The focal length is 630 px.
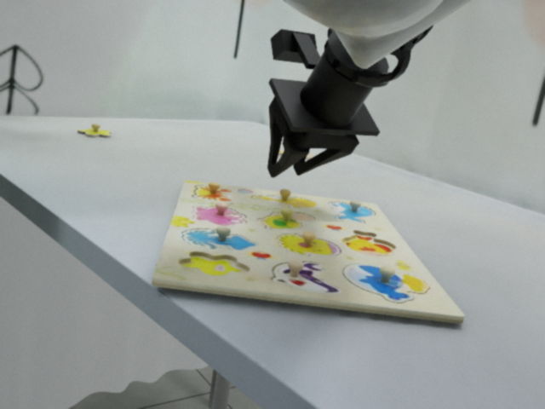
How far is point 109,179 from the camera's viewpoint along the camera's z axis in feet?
2.224

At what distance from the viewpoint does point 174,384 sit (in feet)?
5.367

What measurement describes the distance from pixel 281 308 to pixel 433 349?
0.338 ft

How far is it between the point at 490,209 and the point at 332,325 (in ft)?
1.565

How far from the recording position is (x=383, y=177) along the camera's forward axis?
35.78 inches

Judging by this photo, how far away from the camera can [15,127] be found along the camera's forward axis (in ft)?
2.826

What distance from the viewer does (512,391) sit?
1.201ft

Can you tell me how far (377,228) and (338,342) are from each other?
24.9 cm

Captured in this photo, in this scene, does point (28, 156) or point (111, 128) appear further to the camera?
point (111, 128)

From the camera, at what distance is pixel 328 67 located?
0.563m

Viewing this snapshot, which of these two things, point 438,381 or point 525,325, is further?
point 525,325

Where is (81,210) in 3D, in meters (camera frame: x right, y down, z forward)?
(-0.172, 0.006, 0.563)

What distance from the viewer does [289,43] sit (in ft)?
2.117

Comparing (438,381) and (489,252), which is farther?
(489,252)

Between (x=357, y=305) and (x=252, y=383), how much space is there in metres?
0.106

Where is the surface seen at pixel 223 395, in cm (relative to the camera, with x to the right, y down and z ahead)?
(-10.2, 39.9, 130.8)

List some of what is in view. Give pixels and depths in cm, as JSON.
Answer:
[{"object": "wooden knob puzzle board", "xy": [363, 244], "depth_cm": 58.0}]

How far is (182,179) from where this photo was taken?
0.725 metres
